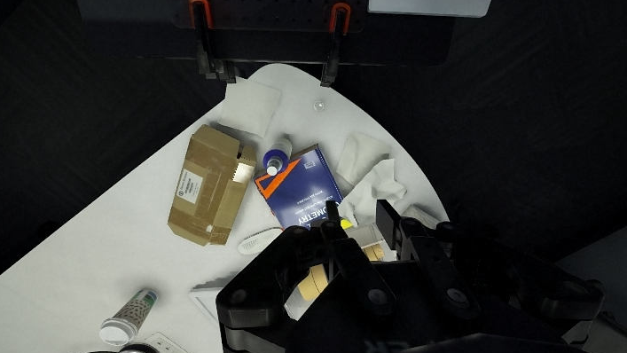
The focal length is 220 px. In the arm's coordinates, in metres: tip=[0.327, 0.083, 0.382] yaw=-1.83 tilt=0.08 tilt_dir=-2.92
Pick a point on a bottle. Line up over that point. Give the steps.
Bottle: at (274, 159)
Where the gripper would land: (319, 132)
Offset right in the image ≈ -0.096 m
Offset up in the image ≈ -0.021 m
Image right, in the arm's axes = (cos(yaw), sin(yaw)) = (cos(-1.83), sin(-1.83)) = (-0.256, -0.967)
Image up, in the arm's axes = (-sin(yaw), cos(yaw)) = (0.967, -0.256)
Move = offset right × image right + offset up × image up = -0.096 × (-0.256, -0.967) + (-0.021) × (0.967, -0.256) = (0.004, 0.098) m
Target = tip + move = (0.327, 0.083) + (0.004, 0.098) = (0.331, 0.181) m
Distance to move = √(0.004² + 0.098²) = 0.098 m
Lined up before the move (within 0.02 m)? 0.098 ≥ 0.02, so no
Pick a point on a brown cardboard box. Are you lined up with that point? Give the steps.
Brown cardboard box: at (221, 181)
Where the gripper would land: (319, 132)
Offset right in the image ≈ -0.239 m
Offset up in the image ≈ -0.097 m
Image right, in the arm's axes = (cos(yaw), sin(yaw)) = (cos(-1.83), sin(-1.83)) = (-0.256, -0.967)
Image up, in the arm's axes = (-sin(yaw), cos(yaw)) = (0.967, -0.256)
Move = offset right × image right + offset up × image up = -0.239 × (-0.256, -0.967) + (-0.097) × (0.967, -0.256) = (-0.033, 0.256) m
Target = tip + move = (0.327, 0.083) + (-0.033, 0.256) = (0.294, 0.339) m
Distance to move = √((-0.033)² + 0.256²) = 0.258 m
Lined up (within 0.02 m)? 0.258 ≥ 0.02, so no
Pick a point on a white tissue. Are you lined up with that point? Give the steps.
White tissue: at (250, 99)
Where the gripper would land: (319, 132)
Offset right in the image ≈ -0.163 m
Offset up in the image ≈ 0.083 m
Image right, in the arm's axes = (cos(yaw), sin(yaw)) = (cos(-1.83), sin(-1.83)) = (-0.256, -0.967)
Image up, in the arm's axes = (-sin(yaw), cos(yaw)) = (0.967, -0.256)
Move = offset right × image right + offset up × image up = -0.163 × (-0.256, -0.967) + 0.083 × (0.967, -0.256) = (0.122, 0.136) m
Target = tip + move = (0.327, 0.083) + (0.122, 0.136) = (0.449, 0.219) m
Distance to move = √(0.122² + 0.136²) = 0.183 m
Lined up (within 0.02 m)? 0.183 ≥ 0.02, so no
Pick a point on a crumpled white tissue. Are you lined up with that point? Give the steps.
Crumpled white tissue: at (383, 183)
Where the gripper would land: (319, 132)
Offset right in the image ≈ 0.173 m
Offset up in the image ≈ -0.140 m
Image right, in the arm's axes = (cos(yaw), sin(yaw)) = (cos(-1.83), sin(-1.83)) = (-0.256, -0.967)
Image up, in the arm's axes = (-sin(yaw), cos(yaw)) = (0.967, -0.256)
Move = offset right × image right + offset up × image up = 0.173 × (-0.256, -0.967) + (-0.140) × (0.967, -0.256) = (-0.180, -0.131) m
Target = tip + move = (0.327, 0.083) + (-0.180, -0.131) = (0.147, -0.048) m
Distance to move = √((-0.180)² + (-0.131)²) = 0.223 m
Lined up (within 0.02 m)? 0.223 ≥ 0.02, so no
